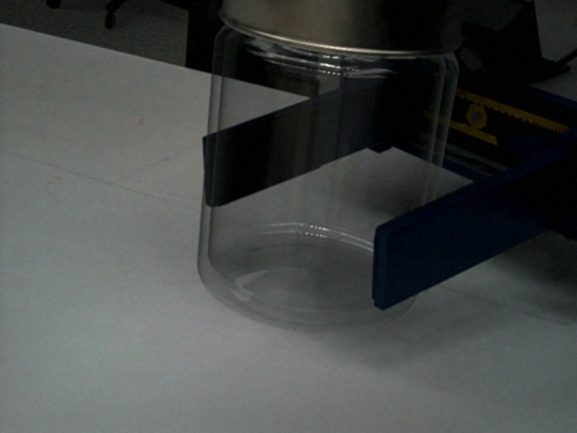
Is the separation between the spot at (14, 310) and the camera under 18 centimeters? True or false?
False.
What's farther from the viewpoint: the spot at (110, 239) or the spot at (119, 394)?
spot at (110, 239)
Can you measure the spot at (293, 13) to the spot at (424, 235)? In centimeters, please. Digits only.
7.5
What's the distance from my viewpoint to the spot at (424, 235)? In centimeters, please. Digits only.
26.2
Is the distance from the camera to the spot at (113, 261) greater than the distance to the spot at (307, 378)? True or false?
True.
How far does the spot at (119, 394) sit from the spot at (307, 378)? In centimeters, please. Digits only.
5.6
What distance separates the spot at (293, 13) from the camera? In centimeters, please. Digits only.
23.7
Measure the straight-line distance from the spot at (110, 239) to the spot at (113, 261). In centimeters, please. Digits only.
1.9
